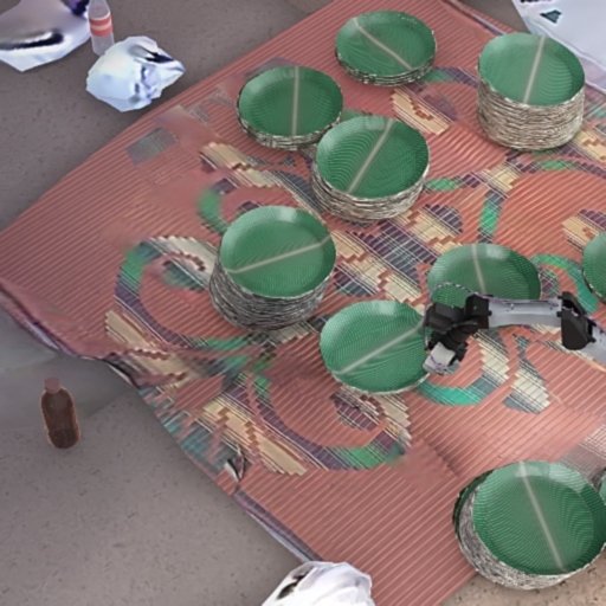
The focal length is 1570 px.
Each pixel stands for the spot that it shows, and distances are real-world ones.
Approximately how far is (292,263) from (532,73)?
997mm

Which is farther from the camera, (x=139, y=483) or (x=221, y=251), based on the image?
(x=221, y=251)

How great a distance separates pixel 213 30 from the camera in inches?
202.74

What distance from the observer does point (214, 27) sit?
16.920ft

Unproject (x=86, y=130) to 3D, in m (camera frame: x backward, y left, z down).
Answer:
(-4.853, 0.667, -0.532)

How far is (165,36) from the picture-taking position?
5134 mm

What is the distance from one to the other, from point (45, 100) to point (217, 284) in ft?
3.426

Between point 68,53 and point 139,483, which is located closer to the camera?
point 139,483

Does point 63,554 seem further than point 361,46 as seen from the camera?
No

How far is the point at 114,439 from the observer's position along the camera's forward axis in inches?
161.51

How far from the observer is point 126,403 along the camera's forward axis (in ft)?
13.708

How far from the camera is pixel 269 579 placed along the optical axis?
382.8 cm

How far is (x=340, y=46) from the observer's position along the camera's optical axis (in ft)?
16.484

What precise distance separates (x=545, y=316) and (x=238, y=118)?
135.7 cm

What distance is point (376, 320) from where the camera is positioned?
432.7cm

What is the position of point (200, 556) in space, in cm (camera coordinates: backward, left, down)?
(-387.2, 25.2, 62.6)

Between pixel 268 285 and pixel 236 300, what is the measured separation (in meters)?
0.095
